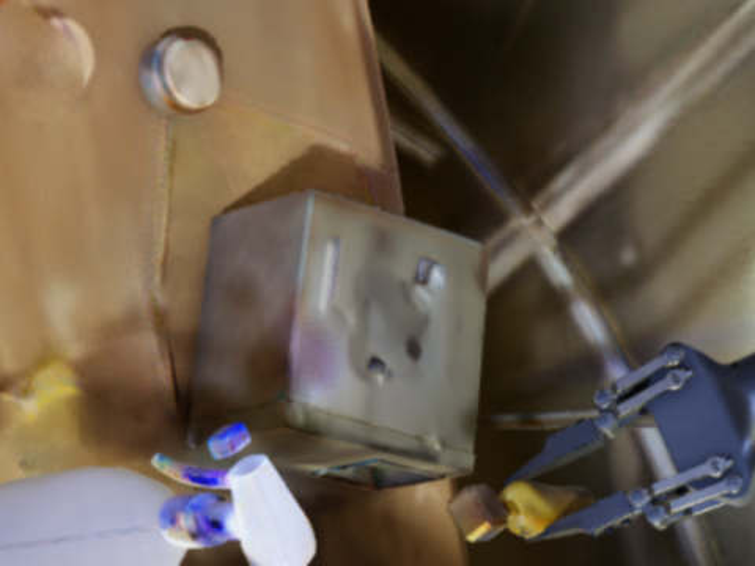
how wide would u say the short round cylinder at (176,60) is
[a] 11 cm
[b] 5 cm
[b] 5 cm

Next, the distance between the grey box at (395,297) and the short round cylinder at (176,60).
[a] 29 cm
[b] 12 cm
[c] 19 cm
[c] 19 cm

